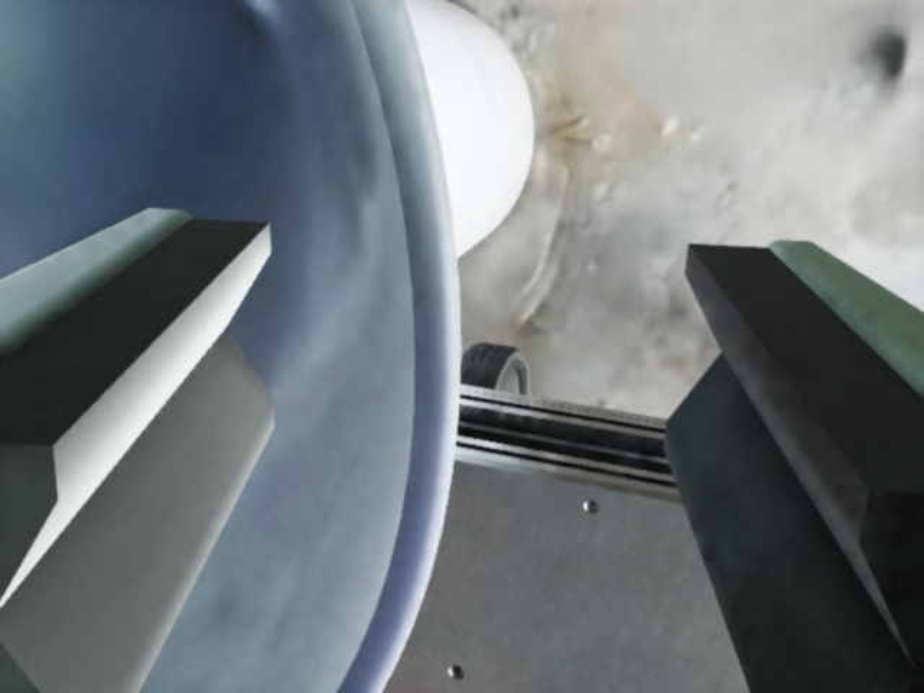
How deep is the spot at 269,71 relative to the fingertips, in the gripper's pointing direction? Say it as you would aloud.
=> Eighty millimetres
From fingertips to the spot at 322,389, what's the distance? Say it as you would aloud.
=> Eighty-eight millimetres
how much to nudge the hand left or right for the spot at 303,585
Say it as you would aloud.
=> Left: twenty-nine millimetres
Measured only along the gripper's pointing direction, how far away from the fingertips is the spot at 303,585? Say it as you would aloud.
=> Forty-nine millimetres
Report the horizontal and vertical correction that brings the gripper in line with the spot at 269,71. Say it as you would aloud.
=> Left: thirty-six millimetres; up: nineteen millimetres
